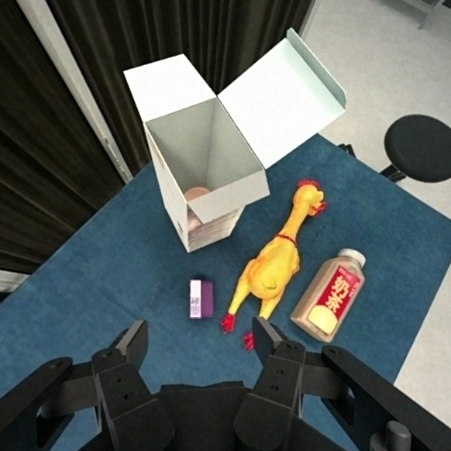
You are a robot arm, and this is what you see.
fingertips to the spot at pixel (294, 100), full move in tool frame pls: Right by 9.1 centimeters, then up by 19.6 centimeters, then forward by 6.1 centimeters.
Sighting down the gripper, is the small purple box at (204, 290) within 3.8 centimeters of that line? Yes.
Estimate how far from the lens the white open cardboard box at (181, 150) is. 27.8 centimeters.
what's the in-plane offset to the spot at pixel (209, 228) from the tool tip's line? Right by 1.5 centimeters, then up by 7.7 centimeters.
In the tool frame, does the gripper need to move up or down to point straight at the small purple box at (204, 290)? Down.
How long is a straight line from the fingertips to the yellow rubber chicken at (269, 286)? 20.3 centimeters.
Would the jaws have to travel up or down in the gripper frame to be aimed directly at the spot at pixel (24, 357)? Down.
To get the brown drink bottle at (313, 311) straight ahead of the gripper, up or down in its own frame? Down.
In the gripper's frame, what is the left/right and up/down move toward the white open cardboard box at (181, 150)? Left by 2.3 centimeters, then up by 18.0 centimeters.
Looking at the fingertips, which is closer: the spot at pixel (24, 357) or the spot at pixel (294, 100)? The spot at pixel (294, 100).
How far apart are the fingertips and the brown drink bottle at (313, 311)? 25.4 centimeters.
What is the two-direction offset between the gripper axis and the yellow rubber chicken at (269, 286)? Right by 10.8 centimeters, then down by 1.2 centimeters.
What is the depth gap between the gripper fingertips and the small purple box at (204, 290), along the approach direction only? 19.7 centimeters.
